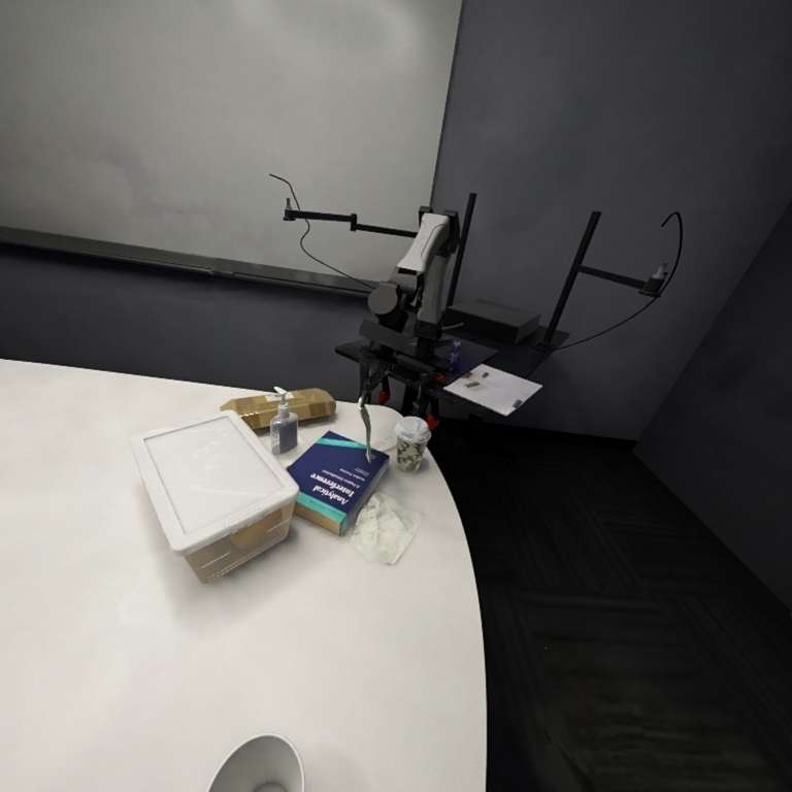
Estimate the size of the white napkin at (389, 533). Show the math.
True size ≈ 11.8 cm
Edges: (358, 516), (408, 543)
Apparent size = √((408 − 358)² + (543 − 516)²) = 57 px
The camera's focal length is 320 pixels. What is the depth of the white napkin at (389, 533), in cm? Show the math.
Distance = focal length × true size / apparent size = 320 × 11.8 / 57 = 66.2 cm
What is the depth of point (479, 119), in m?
1.480
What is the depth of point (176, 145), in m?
1.522
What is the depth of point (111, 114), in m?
1.469
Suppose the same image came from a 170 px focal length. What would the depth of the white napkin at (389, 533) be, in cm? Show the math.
Distance = focal length × true size / apparent size = 170 × 11.8 / 57 = 35.2 cm
